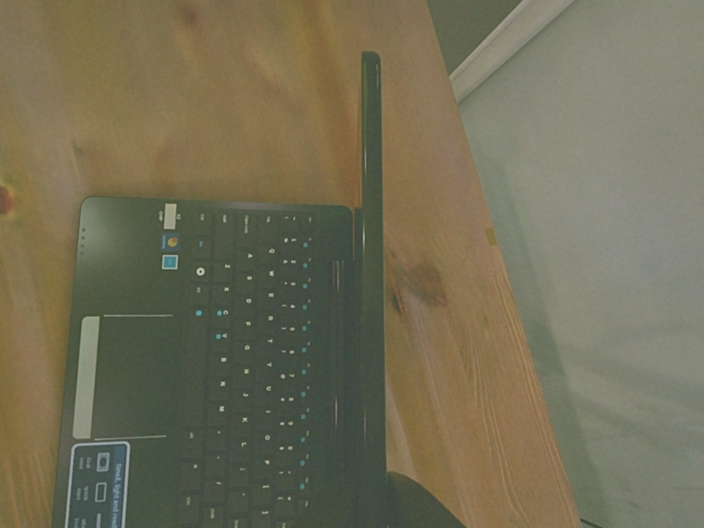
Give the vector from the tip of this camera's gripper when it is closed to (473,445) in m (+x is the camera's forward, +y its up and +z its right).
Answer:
(0.233, -0.099, 0.115)

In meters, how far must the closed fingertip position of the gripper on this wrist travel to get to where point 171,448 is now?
0.189

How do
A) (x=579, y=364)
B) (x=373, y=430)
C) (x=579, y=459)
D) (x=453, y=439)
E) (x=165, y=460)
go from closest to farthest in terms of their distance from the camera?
(x=373, y=430) < (x=165, y=460) < (x=453, y=439) < (x=579, y=364) < (x=579, y=459)

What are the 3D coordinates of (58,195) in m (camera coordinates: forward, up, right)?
(0.283, 0.052, -0.222)

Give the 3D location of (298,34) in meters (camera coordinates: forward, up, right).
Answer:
(0.366, 0.225, -0.052)

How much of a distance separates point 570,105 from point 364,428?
667 mm

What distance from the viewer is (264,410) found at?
27.6 cm

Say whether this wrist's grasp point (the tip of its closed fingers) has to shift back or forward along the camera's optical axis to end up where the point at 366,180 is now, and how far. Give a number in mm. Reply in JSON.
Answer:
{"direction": "back", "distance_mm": 29}

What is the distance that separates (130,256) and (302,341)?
142 millimetres

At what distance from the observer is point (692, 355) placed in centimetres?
52.2

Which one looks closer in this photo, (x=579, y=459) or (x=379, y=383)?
(x=379, y=383)

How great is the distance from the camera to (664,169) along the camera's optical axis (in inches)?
19.60

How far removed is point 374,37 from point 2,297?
0.401 meters

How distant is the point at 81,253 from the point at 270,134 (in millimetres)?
180

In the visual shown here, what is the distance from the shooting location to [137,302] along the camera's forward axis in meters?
0.273

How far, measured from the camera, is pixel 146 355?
0.270m

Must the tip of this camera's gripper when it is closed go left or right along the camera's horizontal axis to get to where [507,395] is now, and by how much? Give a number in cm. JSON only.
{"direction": "right", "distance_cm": 15.8}

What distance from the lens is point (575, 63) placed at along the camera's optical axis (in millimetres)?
569

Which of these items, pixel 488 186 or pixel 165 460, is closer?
pixel 165 460

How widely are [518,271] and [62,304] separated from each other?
0.751m

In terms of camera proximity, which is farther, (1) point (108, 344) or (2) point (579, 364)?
(2) point (579, 364)

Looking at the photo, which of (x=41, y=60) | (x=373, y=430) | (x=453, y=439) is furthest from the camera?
(x=453, y=439)

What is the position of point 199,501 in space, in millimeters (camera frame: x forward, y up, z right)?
(262, -167, -107)

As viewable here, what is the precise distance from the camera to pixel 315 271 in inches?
11.61

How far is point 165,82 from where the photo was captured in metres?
0.319

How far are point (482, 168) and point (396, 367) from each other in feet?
1.916

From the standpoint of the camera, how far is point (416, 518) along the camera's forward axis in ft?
0.328
